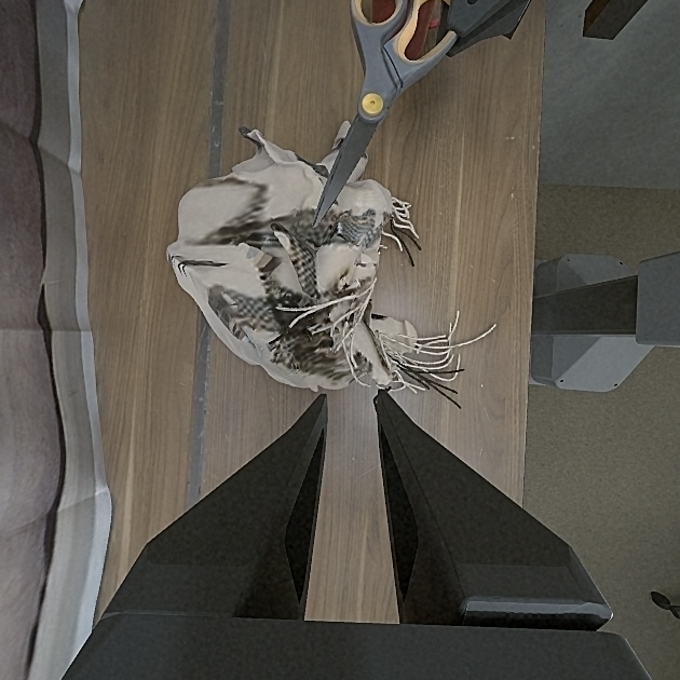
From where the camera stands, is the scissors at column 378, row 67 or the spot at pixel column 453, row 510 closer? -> the spot at pixel column 453, row 510
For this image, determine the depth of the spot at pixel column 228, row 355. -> 14.1in
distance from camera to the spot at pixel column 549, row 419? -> 46.2in
